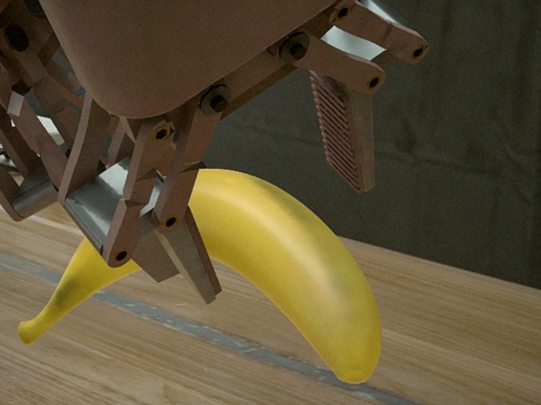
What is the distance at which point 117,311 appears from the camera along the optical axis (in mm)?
826

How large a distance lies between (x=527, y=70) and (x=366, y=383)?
34.7cm

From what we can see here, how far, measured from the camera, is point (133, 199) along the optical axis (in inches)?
14.15

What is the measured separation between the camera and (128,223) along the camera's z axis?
0.365 m

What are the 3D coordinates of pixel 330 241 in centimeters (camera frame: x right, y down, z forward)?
(2.1, 1.4, 43.8)

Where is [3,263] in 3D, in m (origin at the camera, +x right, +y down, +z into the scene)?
(-0.203, 0.047, 0.929)

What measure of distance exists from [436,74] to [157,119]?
2.310ft

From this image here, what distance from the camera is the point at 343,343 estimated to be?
1.343 ft

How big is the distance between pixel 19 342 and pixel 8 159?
1.767ft

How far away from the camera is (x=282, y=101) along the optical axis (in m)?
1.136

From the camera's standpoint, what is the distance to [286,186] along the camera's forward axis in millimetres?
1151

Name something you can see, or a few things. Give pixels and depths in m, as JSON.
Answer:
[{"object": "yellow banana", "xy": [251, 218], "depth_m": 0.454}]

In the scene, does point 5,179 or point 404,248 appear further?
point 404,248

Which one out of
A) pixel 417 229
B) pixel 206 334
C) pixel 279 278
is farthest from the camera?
pixel 417 229

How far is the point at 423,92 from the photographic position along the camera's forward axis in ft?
3.382

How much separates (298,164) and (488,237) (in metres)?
0.212

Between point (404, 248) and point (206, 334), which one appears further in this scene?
point (404, 248)

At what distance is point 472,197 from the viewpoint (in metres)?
1.010
